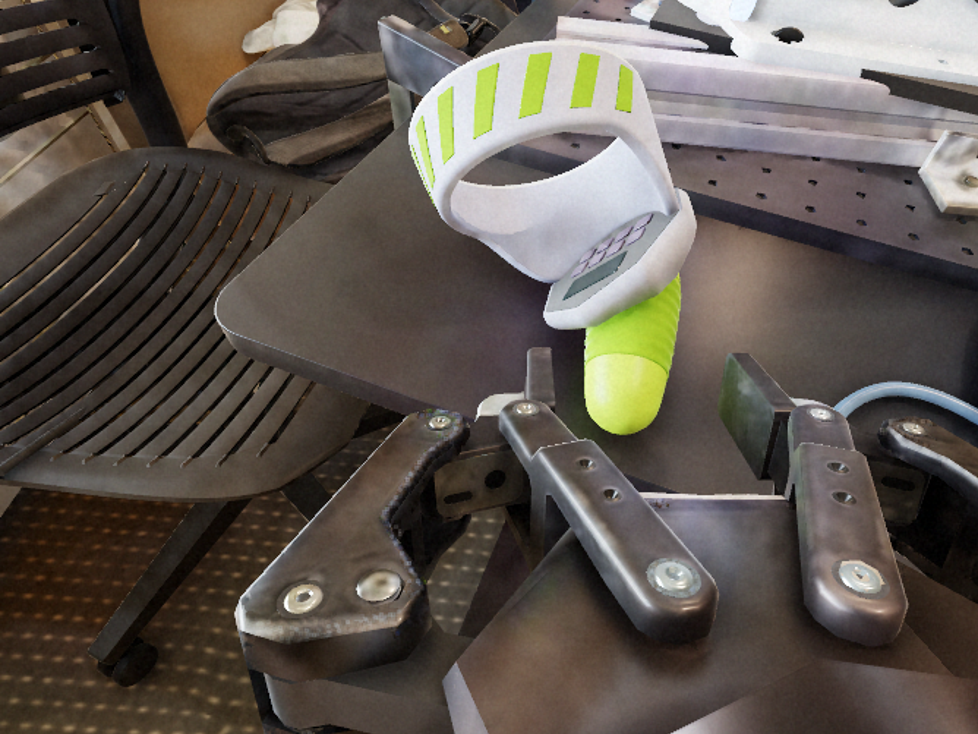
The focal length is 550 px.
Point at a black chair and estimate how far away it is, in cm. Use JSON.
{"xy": [191, 349], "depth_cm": 57.1}
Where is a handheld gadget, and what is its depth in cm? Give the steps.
Pixel: (605, 277)
Edge pixels: (474, 58), (677, 329)
Span in the image = √((677 − 474)² + (329 − 58)²) = 339 px
Actual span ≈ 11.0 cm
Distance from the camera = focal length × actual span / span in the image = 550 × 11.0 / 339 = 17.8 cm
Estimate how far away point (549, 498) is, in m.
0.10
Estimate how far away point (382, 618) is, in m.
0.07
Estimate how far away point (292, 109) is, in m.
0.75
